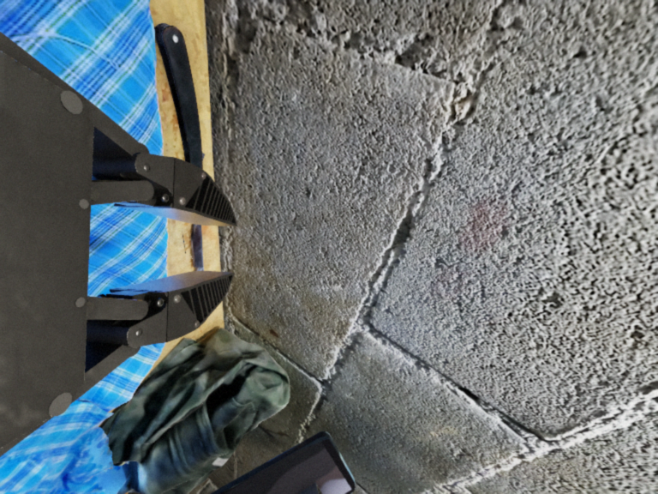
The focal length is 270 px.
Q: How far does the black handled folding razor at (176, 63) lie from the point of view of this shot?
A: approximately 21.4 cm
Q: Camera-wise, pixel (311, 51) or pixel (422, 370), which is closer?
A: pixel (311, 51)
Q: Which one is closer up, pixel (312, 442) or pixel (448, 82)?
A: pixel (448, 82)
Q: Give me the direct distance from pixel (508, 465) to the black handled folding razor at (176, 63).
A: approximately 50.0 cm
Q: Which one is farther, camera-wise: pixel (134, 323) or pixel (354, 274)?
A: pixel (354, 274)
